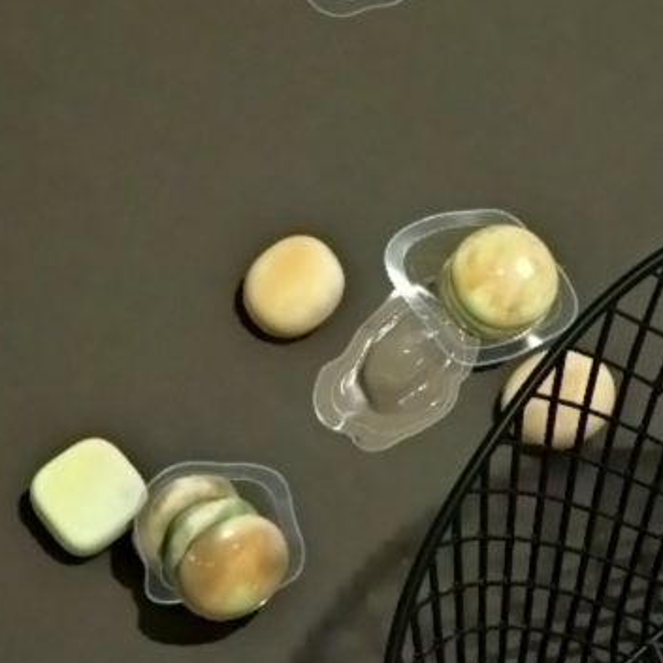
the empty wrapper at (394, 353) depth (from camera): 28.4in
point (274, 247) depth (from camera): 29.2in
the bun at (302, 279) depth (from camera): 28.9in
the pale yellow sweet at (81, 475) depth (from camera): 28.1in
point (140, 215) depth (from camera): 29.8in
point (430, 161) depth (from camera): 30.0in
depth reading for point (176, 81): 30.5in
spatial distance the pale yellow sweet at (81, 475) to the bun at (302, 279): 2.7in
